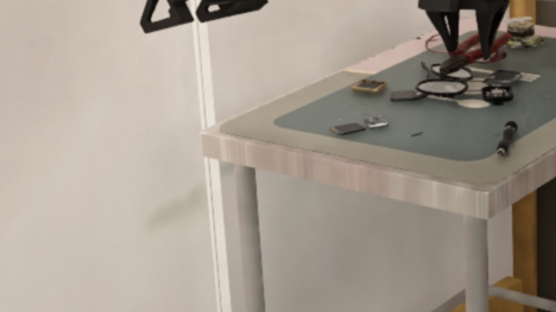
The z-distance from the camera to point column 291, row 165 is 1.80 m.
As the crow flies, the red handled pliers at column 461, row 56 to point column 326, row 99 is 0.19 m.
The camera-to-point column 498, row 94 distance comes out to 1.93 m.
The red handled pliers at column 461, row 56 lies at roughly 1.91 m from the camera.
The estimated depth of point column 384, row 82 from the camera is 2.00 m.
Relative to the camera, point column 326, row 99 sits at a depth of 1.98 m.
